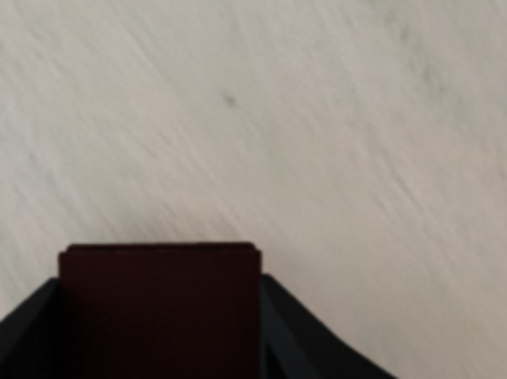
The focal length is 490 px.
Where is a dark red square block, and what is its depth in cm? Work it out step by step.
Location: (164, 354)
Opposite edges: (60, 330), (260, 330)
Size in pixels = 260 - 60 = 200 px
Actual size ≈ 4.3 cm
Depth = focal length * actual size / size in pixels = 490 * 4.3 / 200 = 10.5 cm
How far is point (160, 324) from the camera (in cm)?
10.5
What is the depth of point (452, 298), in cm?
14.4
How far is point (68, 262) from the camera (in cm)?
10.5
